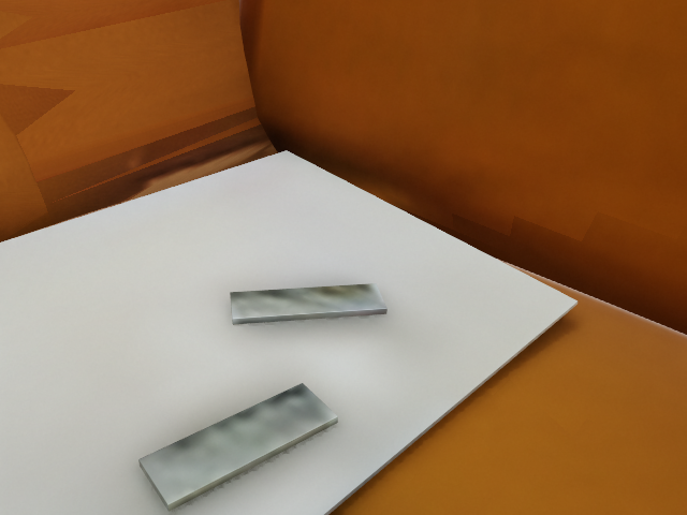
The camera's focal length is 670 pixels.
> What's the length of the vector from the surface at [191, 134] to the metal strip near [284, 418]?
A: 24.7 cm
B: 11.5 cm
C: 113.3 cm
D: 52.9 cm
A
> The metal strip near [284, 418]: less than 14 cm from camera?
A: Yes
B: No
B
> distance from camera to the surface at [388, 466]?
A: 20.7 cm
B: 38.5 cm
C: 11.2 cm
A
> Distance of the surface at [15, 199] from the lens?
A: 20.6 cm
B: 34.0 cm
B
> how far away is the surface at [71, 502] from the camera in this shot
A: 10.8 cm
B: 18.8 cm
B
> The surface at [191, 134] is how far from the camera?
A: 175.5 cm
B: 85.0 cm
C: 19.9 cm
D: 41.2 cm
D
